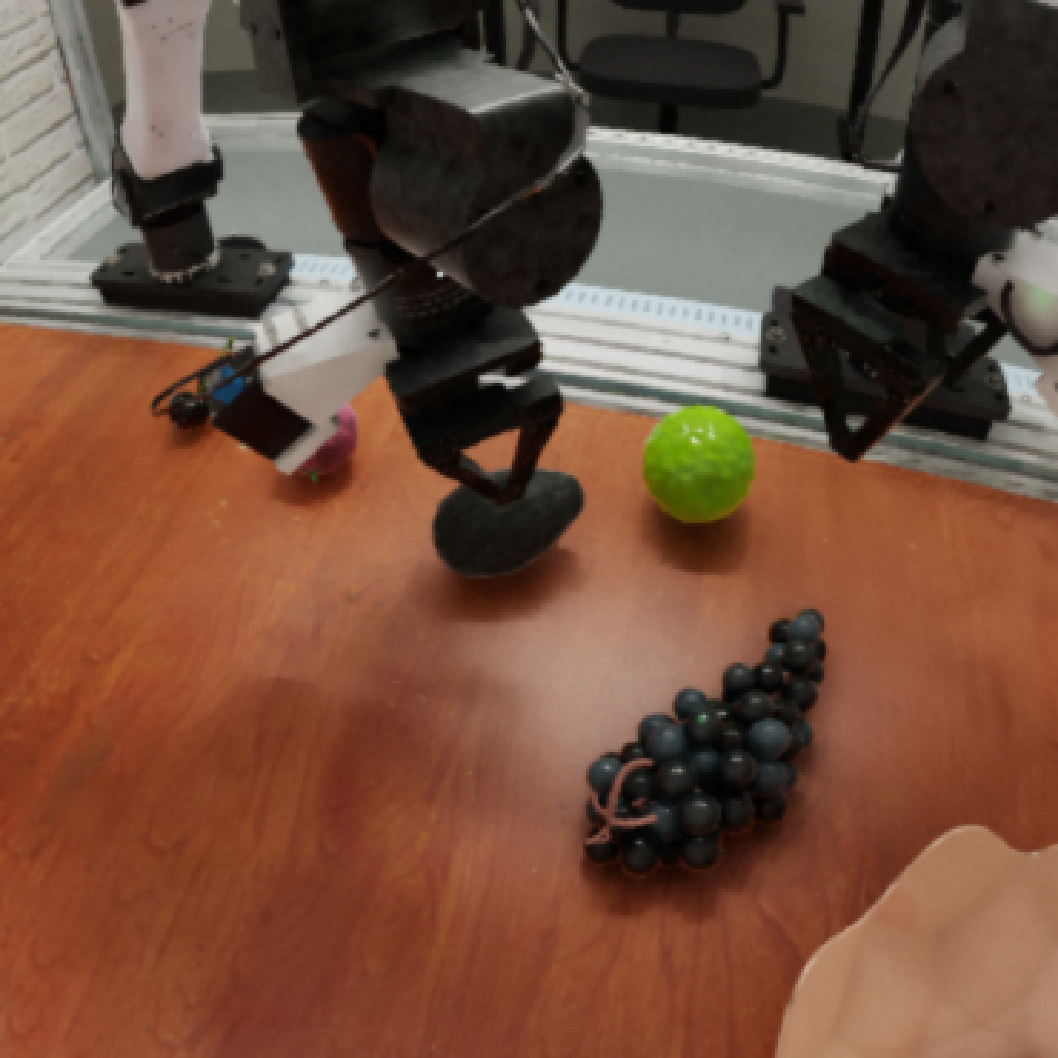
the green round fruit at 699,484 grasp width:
0.067 meters
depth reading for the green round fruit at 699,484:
0.479 meters
